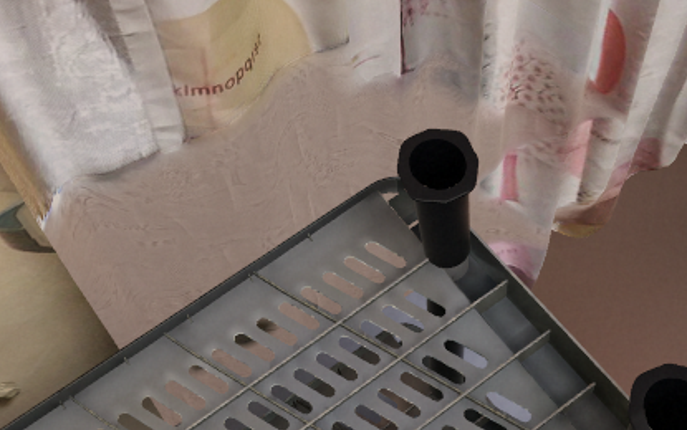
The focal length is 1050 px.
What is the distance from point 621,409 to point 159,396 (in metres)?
0.285

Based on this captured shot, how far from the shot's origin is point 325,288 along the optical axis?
68.8 centimetres

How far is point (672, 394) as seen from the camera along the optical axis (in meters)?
0.544

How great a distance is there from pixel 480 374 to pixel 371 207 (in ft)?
0.440

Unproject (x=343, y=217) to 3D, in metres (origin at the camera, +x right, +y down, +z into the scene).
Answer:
(0.000, 0.002, 0.708)

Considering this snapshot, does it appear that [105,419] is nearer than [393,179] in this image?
Yes

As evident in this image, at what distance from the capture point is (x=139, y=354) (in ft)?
2.211

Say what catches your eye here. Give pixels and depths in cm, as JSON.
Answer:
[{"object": "grey plastic shelf rack", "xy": [555, 394], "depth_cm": 66.4}, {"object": "black tube", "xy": [659, 424], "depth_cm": 58.7}]

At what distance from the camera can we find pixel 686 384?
1.732ft

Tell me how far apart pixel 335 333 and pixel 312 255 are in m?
0.056

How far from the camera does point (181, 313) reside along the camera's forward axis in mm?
672

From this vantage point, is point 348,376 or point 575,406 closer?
point 575,406

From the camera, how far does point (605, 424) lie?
25.73 inches

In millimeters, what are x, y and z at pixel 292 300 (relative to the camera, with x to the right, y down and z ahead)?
(-34, 56, 686)

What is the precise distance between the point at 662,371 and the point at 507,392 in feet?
0.471

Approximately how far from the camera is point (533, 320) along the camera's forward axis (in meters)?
0.681

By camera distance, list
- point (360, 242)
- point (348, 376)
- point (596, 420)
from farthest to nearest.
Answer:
point (348, 376) → point (360, 242) → point (596, 420)

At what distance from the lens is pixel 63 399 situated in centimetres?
65.9
